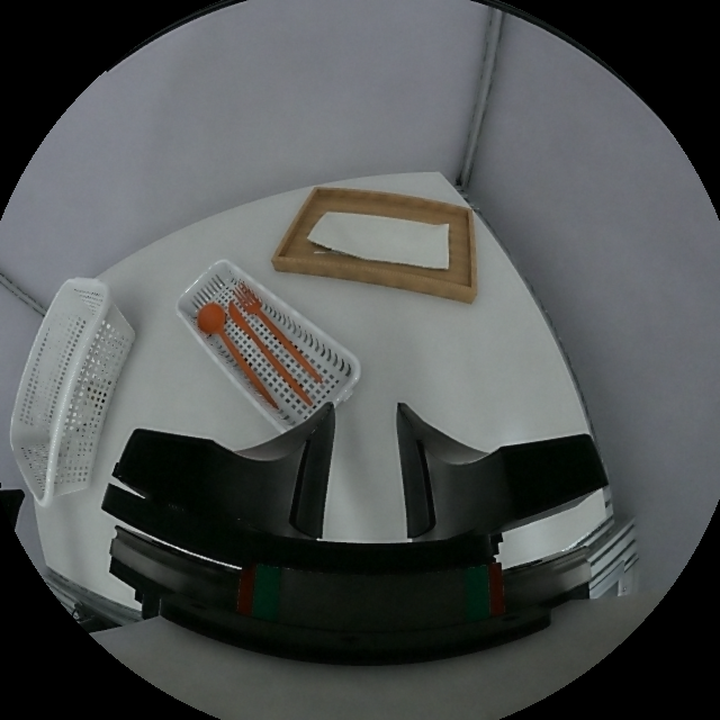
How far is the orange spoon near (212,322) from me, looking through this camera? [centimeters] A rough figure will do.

32 centimeters

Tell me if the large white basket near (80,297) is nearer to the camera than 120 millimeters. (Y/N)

N

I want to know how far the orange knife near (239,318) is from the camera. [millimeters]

323 millimeters

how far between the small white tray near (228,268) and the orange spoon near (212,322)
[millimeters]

81 millimeters

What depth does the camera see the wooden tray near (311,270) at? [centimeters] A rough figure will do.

34 centimeters

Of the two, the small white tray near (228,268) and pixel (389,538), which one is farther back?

the small white tray near (228,268)

